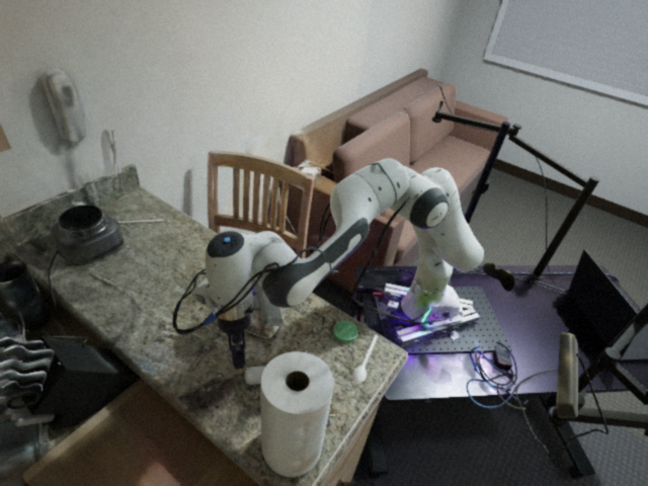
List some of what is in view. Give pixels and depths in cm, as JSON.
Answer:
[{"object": "wooden chair", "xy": [239, 159], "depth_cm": 175.4}, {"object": "white paper towel roll", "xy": [297, 419], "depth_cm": 73.5}, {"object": "laptop", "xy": [616, 314], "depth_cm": 145.8}, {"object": "knife block", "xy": [79, 366], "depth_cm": 98.8}]

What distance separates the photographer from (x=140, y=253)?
1370mm

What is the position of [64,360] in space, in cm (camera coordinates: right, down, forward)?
(-59.7, 27.1, 96.2)

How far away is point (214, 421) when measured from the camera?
98.1 cm

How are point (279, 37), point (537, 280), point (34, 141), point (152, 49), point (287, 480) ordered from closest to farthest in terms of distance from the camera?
1. point (287, 480)
2. point (34, 141)
3. point (152, 49)
4. point (537, 280)
5. point (279, 37)

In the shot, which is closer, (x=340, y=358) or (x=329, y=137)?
(x=340, y=358)

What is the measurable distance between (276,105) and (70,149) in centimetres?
103.5

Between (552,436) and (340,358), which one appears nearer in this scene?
(340,358)

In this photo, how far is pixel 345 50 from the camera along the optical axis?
2397 millimetres

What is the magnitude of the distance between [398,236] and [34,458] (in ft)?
5.600

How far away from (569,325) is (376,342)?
2.954ft

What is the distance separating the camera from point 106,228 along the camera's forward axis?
52.28 inches

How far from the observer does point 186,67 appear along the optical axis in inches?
62.22

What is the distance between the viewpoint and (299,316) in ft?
4.056

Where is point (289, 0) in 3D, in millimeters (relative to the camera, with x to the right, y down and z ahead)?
(-155, -1076, 1857)

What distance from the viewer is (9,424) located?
3.406 ft

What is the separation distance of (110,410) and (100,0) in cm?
116.2

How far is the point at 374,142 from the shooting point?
2391 mm
